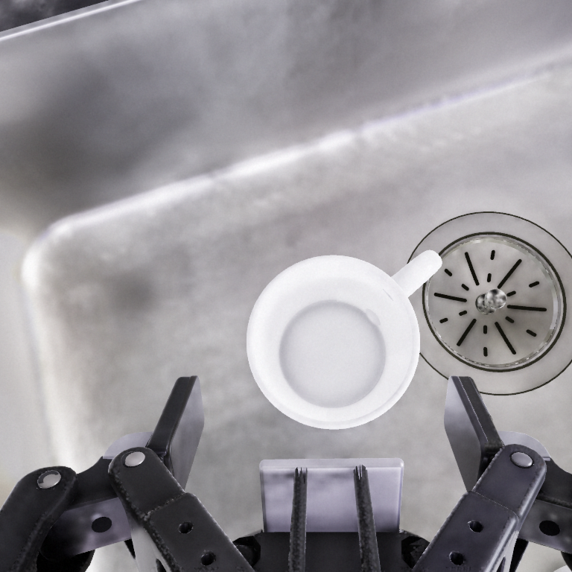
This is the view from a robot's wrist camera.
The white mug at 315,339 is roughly 7 cm across.
